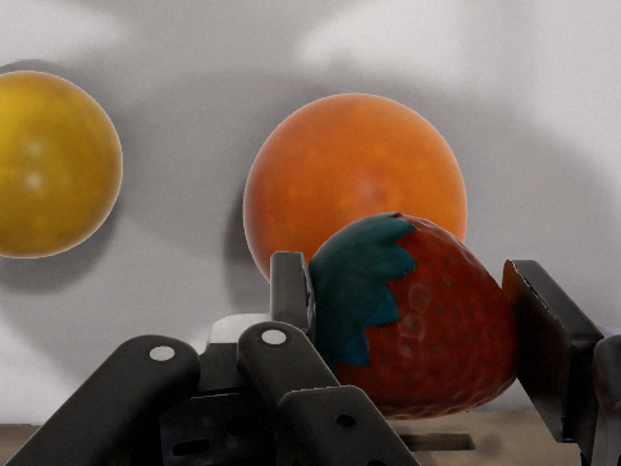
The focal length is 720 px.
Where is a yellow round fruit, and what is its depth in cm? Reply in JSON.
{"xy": [33, 192], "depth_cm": 21.0}
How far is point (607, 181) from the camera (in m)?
0.258
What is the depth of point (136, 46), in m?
0.253
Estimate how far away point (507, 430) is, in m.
0.275
